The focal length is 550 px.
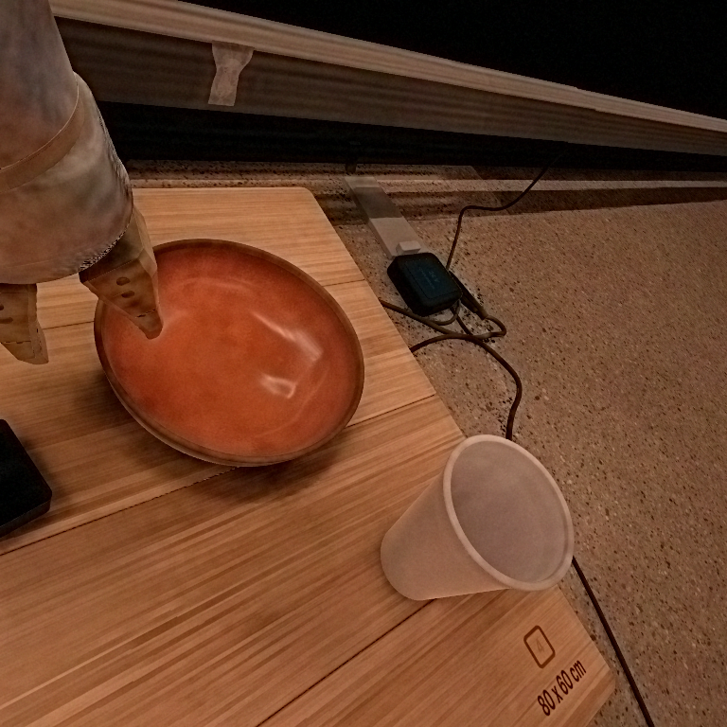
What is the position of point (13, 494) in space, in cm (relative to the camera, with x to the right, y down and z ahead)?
(-20.2, 7.6, 31.8)

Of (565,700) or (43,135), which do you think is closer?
(43,135)

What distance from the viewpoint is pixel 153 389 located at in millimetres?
411

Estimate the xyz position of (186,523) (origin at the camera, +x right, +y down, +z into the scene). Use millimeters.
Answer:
(-123, 111, 380)

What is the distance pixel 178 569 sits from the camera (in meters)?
0.362

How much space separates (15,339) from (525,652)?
0.433 meters

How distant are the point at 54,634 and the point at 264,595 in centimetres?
12.6

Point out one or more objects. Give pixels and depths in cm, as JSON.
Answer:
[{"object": "orange bowl", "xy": [262, 334], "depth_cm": 49.0}, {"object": "white cup", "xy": [456, 531], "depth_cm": 32.8}, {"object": "black charger", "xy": [434, 281], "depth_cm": 140.5}]

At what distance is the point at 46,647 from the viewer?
0.309m

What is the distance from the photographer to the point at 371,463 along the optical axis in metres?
0.481

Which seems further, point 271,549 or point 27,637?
point 271,549

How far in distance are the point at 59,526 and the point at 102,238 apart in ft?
0.666

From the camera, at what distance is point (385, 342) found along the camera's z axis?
1.880 feet

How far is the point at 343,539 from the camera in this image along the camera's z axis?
42.9cm

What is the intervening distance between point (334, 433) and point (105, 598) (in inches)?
7.08

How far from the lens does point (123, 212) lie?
24.7 cm

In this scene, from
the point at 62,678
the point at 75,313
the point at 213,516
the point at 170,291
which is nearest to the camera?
the point at 62,678

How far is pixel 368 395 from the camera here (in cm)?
52.2
